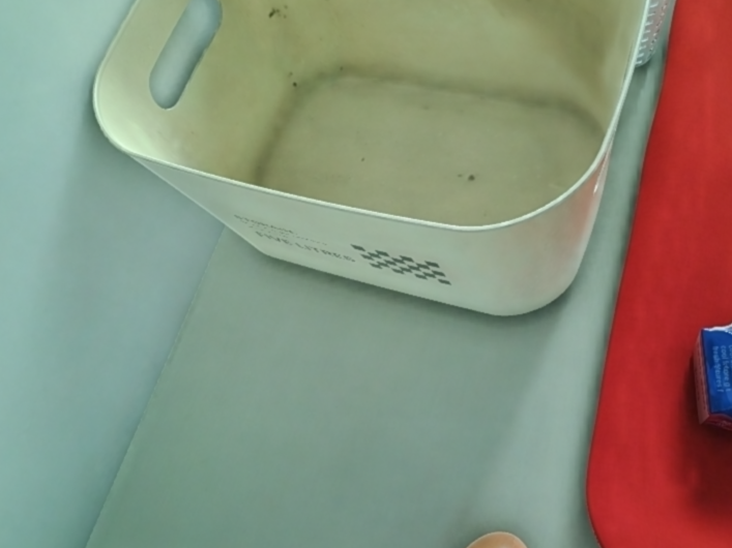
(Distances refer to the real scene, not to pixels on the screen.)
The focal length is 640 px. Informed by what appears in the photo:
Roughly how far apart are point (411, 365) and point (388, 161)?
140mm

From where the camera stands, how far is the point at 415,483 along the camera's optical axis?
0.349 m

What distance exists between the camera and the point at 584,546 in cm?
31.4

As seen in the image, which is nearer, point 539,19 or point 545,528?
point 545,528

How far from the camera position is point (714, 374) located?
0.284 metres

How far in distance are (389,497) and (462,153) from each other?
8.58 inches

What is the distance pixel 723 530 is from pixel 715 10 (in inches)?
12.25

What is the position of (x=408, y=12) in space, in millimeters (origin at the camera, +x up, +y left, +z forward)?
(161, -27, 396)

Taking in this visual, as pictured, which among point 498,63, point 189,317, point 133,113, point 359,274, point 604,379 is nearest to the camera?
point 604,379

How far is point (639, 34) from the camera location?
0.249m

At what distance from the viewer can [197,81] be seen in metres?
0.385

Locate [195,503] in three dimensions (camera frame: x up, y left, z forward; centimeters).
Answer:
(-13.3, 9.8, 38.1)

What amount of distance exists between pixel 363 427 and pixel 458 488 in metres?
0.064

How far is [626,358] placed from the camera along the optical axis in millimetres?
318

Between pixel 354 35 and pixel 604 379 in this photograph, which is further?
pixel 354 35

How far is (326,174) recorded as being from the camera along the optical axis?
0.439 m

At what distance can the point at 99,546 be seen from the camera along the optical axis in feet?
1.272

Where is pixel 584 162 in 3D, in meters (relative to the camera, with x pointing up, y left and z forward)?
(0.070, -0.136, 0.389)

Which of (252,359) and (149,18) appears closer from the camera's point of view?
(149,18)

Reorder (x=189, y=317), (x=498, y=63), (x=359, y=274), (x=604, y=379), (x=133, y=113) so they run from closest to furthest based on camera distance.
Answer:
1. (x=604, y=379)
2. (x=133, y=113)
3. (x=359, y=274)
4. (x=498, y=63)
5. (x=189, y=317)

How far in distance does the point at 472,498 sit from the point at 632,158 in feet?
0.741

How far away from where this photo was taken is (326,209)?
26.5 centimetres

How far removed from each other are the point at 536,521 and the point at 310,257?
0.629 feet
